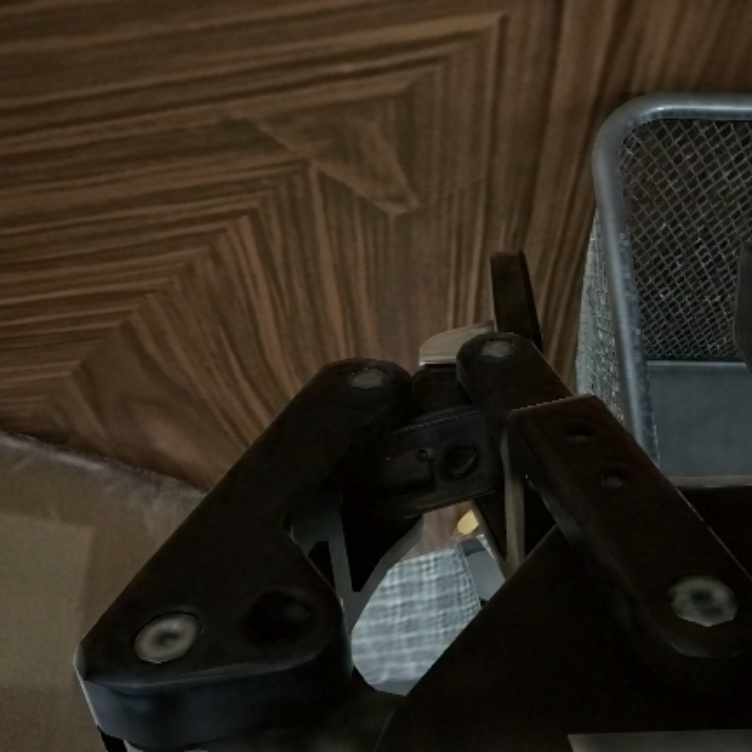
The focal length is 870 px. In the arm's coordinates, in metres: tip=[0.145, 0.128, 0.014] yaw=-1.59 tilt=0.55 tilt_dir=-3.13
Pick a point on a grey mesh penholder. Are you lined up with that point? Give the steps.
Grey mesh penholder: at (683, 411)
Spot straight below the gripper: (599, 131)
Gap right in the picture ≈ 0.034 m
Gap up in the picture ≈ -0.102 m
Picture right, in the arm's axes = (cos(yaw), sin(yaw)) = (cos(-1.59), sin(-1.59)) = (-0.019, -1.000)
Picture up, in the arm's axes = (-sin(yaw), cos(yaw)) = (1.000, -0.019)
Move = gap right × picture right + gap up × picture up = 0.034 × (-0.019, -1.000) + (-0.102) × (1.000, -0.019) = (-0.103, -0.032) m
Target = tip + move = (0.145, 0.128) + (-0.103, -0.032) = (0.042, 0.096) m
Length of the move = √((-0.103)² + (-0.032)²) = 0.108 m
Lined up (within 0.02 m)? 0.108 ≥ 0.02, so no
